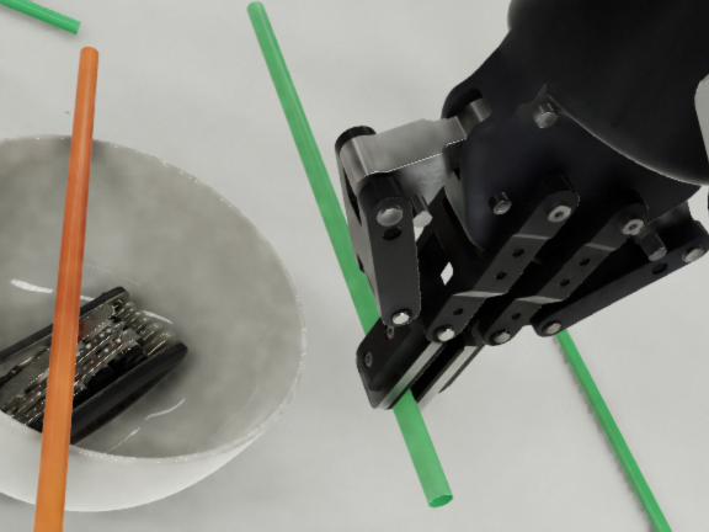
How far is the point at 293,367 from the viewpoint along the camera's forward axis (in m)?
0.38

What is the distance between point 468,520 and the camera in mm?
476

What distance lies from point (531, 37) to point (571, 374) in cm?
40.0

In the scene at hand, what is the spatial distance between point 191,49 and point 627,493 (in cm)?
38.3

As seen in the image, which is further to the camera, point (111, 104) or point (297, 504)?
point (111, 104)

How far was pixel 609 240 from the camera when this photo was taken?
0.864ft

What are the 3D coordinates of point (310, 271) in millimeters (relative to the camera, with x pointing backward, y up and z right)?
(-544, -3, -24)

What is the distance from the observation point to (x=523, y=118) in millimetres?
228

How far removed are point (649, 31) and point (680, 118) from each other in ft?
0.07

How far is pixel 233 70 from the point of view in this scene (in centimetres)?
64.1

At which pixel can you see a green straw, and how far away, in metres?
[297, 120], 0.394 metres

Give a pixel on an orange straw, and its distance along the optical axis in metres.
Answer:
(54, 485), 0.285 metres

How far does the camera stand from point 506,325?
0.29 meters

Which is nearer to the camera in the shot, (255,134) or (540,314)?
(540,314)

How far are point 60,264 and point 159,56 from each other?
11.76 inches

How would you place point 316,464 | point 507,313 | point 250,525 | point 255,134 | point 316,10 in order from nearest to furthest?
point 507,313, point 250,525, point 316,464, point 255,134, point 316,10

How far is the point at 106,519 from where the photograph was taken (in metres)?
0.39

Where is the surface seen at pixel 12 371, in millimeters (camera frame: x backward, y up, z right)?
(-379, -40, -131)

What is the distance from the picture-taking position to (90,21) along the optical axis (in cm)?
60.3
